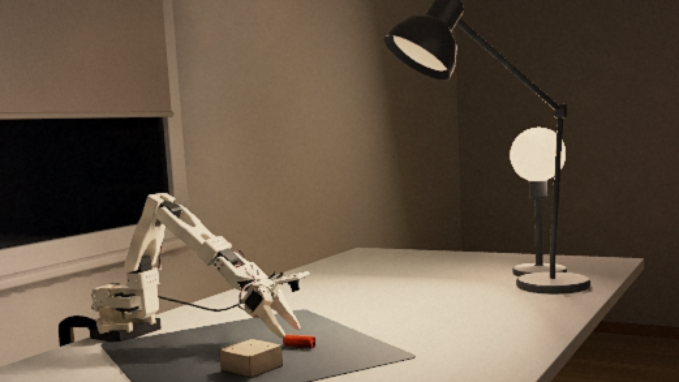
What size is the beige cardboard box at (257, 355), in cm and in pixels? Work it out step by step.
Actual size ~ 9.4 cm
Edges: (221, 368), (281, 348)
Apparent size = sqrt((281 - 221)**2 + (368 - 348)**2) = 63 px
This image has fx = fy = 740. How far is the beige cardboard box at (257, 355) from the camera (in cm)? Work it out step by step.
Depth = focal length * actual size / apparent size = 740 * 9.4 / 63 = 110.4 cm
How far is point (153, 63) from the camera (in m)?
2.08
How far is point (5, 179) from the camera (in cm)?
171.4
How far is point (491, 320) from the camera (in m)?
1.33
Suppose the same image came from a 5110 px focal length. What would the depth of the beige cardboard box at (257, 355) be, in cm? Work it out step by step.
Depth = focal length * actual size / apparent size = 5110 * 9.4 / 63 = 762.4 cm
